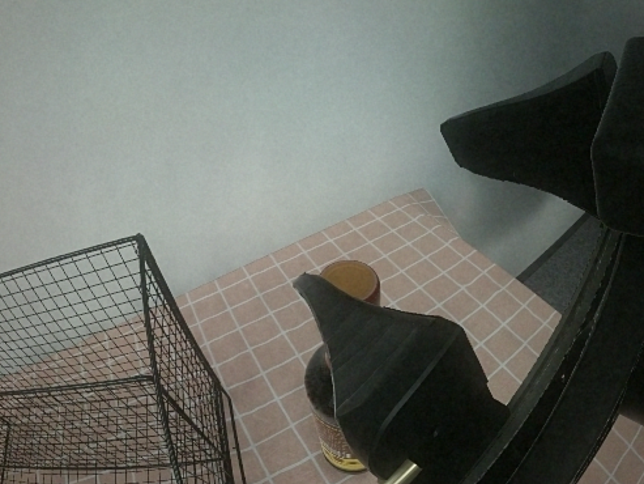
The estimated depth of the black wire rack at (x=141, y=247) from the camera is 0.21 m.
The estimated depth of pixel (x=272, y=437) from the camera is 0.33 m.
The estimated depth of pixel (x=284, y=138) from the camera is 0.45 m.
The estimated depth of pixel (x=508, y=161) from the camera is 0.11 m.
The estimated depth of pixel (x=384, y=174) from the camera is 0.59 m.
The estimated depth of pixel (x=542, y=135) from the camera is 0.09 m.
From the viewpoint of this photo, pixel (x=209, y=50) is 0.34 m away.
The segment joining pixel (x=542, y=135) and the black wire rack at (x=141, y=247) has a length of 0.22 m.
